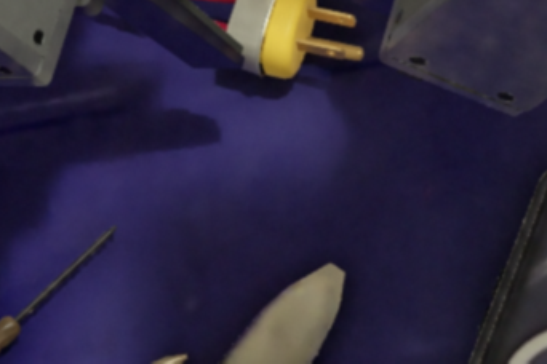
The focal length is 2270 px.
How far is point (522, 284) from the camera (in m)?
0.740
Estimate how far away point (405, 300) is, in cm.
74.0
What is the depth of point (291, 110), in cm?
76.9
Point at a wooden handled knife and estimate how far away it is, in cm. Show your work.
Location: (320, 292)
Opposite edges: (265, 305), (319, 348)
Span in pixels = sqrt((319 - 265)**2 + (348 - 305)**2) = 69 px
True span ~ 2.3 cm
Distance from the camera = focal length * true span / span in pixels = 2270 * 2.3 / 69 = 75.7 cm
